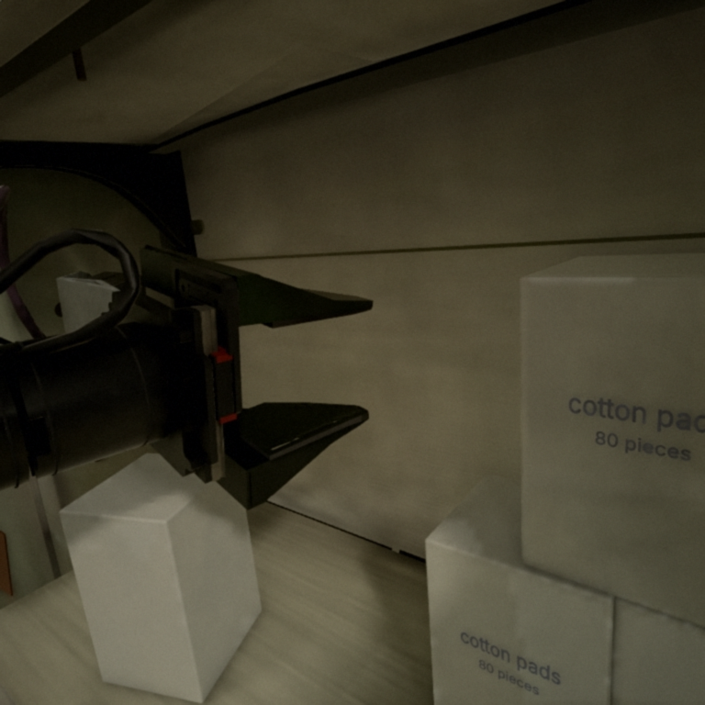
Query: If I'm looking through this camera, how far away is point (525, 297)?
Result: approx. 23.4 centimeters
Query: Along the viewing direction, how far away is point (359, 600)?
Result: approx. 46.0 centimeters
Query: From point (359, 600), how far is the white box located at (151, 584)?
Result: approx. 18.8 centimeters
Query: Compute the depth difference, the white box located at (151, 584) minus point (100, 352).
Result: approx. 14.2 centimeters
Query: Quick sanity check: point (697, 643) more than 9 centimeters out from the camera?
Result: yes
Query: Estimate how far point (525, 297) lies from point (100, 352) in the physical scene.
Result: approx. 18.4 centimeters
Query: how far away is point (692, 557) from point (184, 455)
Result: approx. 22.0 centimeters
Query: What distance separates point (692, 557) from the camera?
Result: approx. 21.6 centimeters
